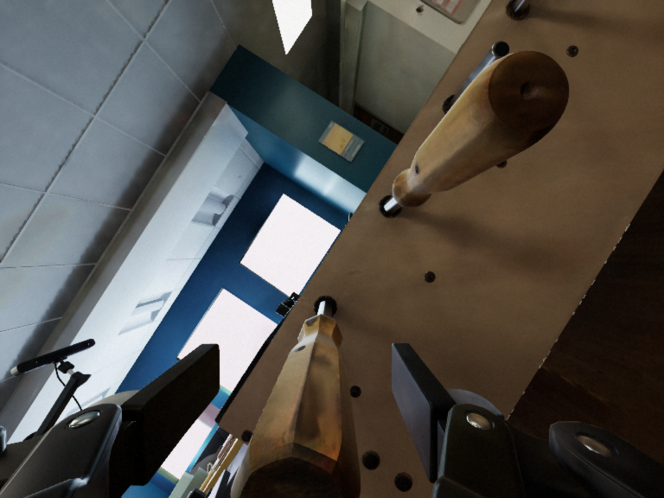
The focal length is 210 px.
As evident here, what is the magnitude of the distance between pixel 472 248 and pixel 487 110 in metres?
0.225

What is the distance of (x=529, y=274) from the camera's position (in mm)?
260

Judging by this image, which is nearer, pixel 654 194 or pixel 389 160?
pixel 389 160

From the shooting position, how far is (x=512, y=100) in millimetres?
75

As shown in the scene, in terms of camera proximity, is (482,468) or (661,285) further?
(661,285)

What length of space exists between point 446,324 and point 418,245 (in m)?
0.104

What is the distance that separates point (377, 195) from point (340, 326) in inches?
6.67

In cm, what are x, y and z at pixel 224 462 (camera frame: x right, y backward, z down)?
(-45.2, -88.5, 89.9)

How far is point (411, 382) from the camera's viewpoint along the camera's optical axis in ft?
0.225

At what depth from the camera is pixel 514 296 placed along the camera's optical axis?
0.260 meters

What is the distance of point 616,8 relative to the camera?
0.873ft

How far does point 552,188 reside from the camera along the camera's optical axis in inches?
10.32

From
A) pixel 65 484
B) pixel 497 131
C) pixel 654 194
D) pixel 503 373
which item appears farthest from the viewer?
pixel 654 194

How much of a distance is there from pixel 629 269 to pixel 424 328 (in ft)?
3.176

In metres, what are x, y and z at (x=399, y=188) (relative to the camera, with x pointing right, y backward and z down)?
(0.057, -0.180, -0.051)

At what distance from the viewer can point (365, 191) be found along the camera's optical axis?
6.464 ft

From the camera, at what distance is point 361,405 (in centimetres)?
25.9
